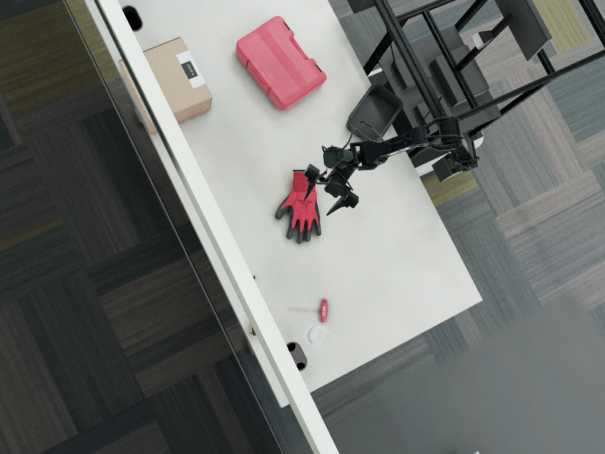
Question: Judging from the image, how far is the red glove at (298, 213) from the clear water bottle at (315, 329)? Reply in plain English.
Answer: 0.41 meters

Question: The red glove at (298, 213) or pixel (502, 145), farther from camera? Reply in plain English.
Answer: Looks like pixel (502, 145).

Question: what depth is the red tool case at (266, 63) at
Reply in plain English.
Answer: 2.24 meters, roughly.

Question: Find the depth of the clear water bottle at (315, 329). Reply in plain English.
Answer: It's roughly 2.01 meters from the lens.

